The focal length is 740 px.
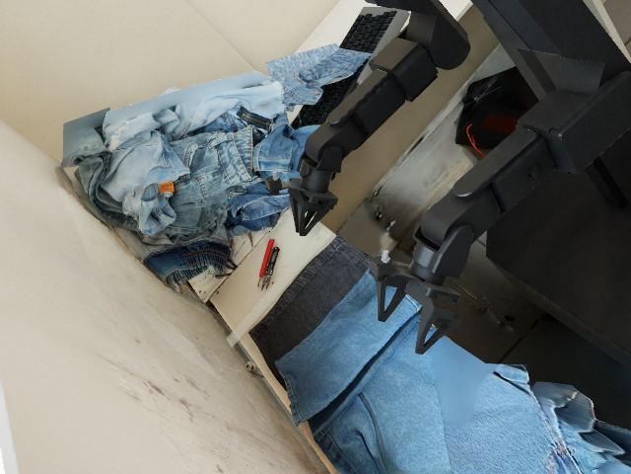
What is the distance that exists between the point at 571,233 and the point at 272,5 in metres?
0.953

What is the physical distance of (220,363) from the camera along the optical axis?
134.6 cm

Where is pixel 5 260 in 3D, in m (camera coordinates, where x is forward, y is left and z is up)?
(0.974, 0.406, -0.030)

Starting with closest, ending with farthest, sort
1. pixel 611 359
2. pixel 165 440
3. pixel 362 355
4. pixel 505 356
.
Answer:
pixel 165 440, pixel 362 355, pixel 611 359, pixel 505 356

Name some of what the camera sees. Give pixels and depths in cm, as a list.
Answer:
- black denim trousers [331, 265]: 145.7 cm

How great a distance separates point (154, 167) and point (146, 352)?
55.0 cm

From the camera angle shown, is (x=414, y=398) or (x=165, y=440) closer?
(x=165, y=440)

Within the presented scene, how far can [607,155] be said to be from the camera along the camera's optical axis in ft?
4.835

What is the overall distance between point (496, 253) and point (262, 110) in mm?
680

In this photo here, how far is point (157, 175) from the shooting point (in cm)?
151.9

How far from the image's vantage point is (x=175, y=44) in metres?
1.875

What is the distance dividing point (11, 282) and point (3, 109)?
3.184 feet

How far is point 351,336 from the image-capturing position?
4.249ft

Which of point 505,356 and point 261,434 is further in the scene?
point 505,356

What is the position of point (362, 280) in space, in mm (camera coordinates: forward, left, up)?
(1366, -86, -81)

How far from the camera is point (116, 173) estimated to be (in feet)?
5.264

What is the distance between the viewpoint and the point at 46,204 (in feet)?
4.533

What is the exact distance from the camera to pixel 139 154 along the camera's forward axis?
1.587 metres
